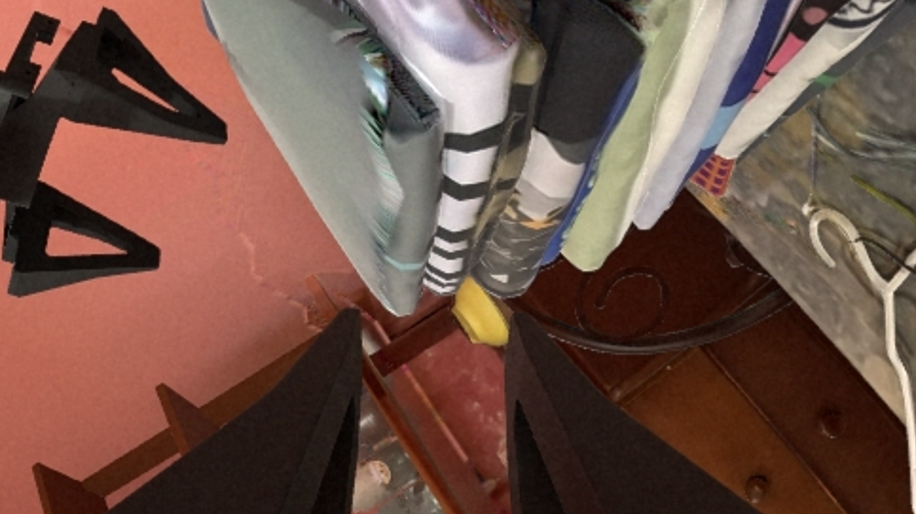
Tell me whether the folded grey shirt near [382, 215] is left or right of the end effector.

left

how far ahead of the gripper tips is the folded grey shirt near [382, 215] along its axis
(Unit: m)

0.134 m

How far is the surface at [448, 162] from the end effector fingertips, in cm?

12.5 cm

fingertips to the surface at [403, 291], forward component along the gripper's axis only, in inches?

7.2 in

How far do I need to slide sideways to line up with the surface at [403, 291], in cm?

1.4 cm left

